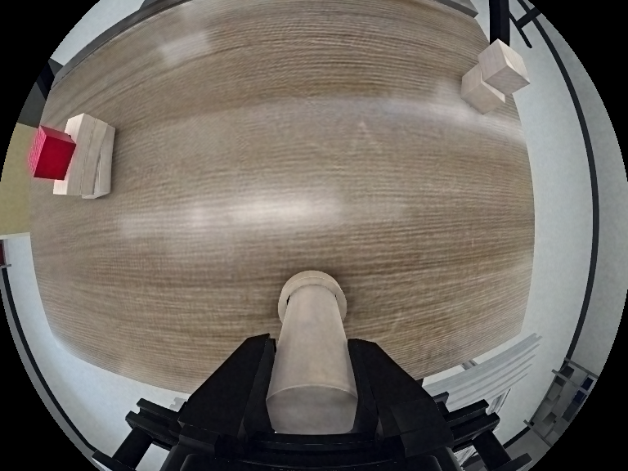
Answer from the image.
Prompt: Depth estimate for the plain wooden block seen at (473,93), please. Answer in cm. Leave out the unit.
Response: 11.8

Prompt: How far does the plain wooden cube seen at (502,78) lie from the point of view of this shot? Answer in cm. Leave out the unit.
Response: 8.8

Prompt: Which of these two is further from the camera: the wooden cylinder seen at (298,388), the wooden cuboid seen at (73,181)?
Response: wooden cuboid

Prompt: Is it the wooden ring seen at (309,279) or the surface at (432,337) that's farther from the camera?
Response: surface at (432,337)

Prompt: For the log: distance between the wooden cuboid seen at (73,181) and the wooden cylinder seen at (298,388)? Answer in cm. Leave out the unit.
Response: 19.0

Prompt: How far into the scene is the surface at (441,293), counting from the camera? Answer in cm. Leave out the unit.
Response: 14.5

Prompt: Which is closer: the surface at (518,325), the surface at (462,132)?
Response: surface at (462,132)

